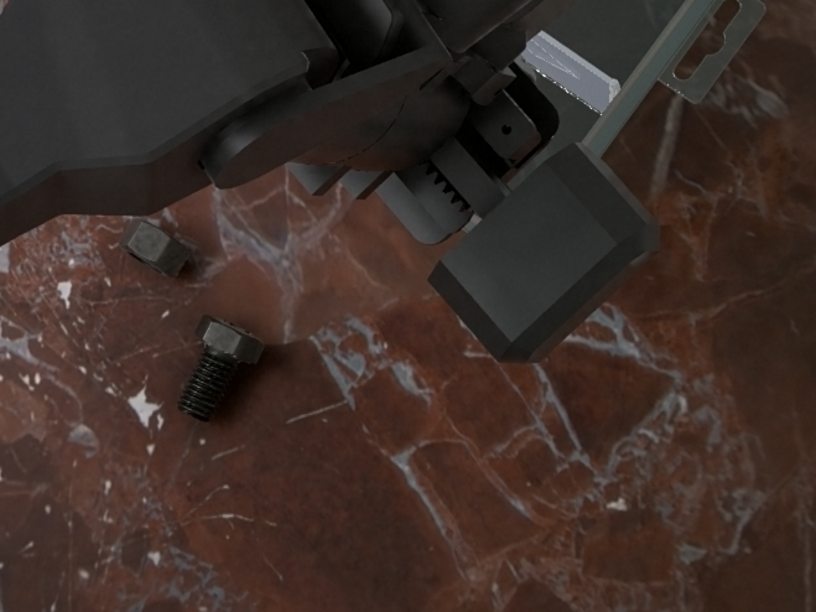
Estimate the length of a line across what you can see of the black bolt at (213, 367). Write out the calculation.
Physical size ≈ 3.4 cm
Edges: (190, 416), (235, 325)
Apparent size = sqrt((235 - 190)^2 + (416 - 325)^2) = 102 px
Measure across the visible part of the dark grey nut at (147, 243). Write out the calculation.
Physical size ≈ 2.2 cm
Edges: (126, 230), (182, 265)
Apparent size = sqrt((182 - 126)^2 + (265 - 230)^2) = 66 px
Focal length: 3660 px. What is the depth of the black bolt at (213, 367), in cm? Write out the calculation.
Depth = focal length * physical size / apparent size = 3660 * 3.4 / 102 = 122.0 cm
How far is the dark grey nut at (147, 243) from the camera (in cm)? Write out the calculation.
Depth = focal length * physical size / apparent size = 3660 * 2.2 / 66 = 122.0 cm
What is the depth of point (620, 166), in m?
1.25
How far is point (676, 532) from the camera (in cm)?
121.5
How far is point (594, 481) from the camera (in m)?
1.22
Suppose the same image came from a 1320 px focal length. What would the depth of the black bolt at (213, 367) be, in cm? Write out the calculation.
Depth = focal length * physical size / apparent size = 1320 * 3.4 / 102 = 44.0 cm
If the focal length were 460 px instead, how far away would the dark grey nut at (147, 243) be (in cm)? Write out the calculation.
Depth = focal length * physical size / apparent size = 460 * 2.2 / 66 = 15.3 cm
